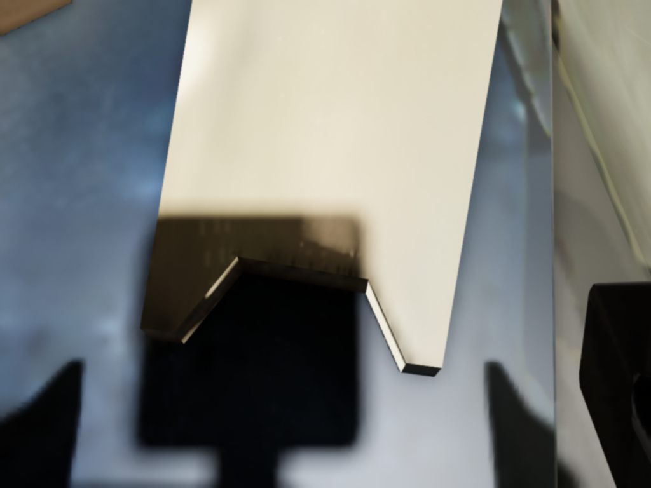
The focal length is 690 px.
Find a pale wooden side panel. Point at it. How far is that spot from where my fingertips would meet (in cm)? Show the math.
Where the fingertips would meet: at (282, 332), depth ≈ 8.9 cm
Pale wooden side panel: at (346, 166), depth ≈ 14.2 cm
Forward = object depth - fingertip depth = 14.2 - 8.9 = 5.3 cm
Right of the fingertips ≈ 1.0 cm
Down from the fingertips ≈ -2.7 cm
Straight-line distance = √(forward² + right² + down²) = √(5.3² + 1.0² + (-2.7)²) = 6.0 cm
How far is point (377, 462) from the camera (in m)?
0.131
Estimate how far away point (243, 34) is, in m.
0.154
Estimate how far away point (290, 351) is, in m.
0.139
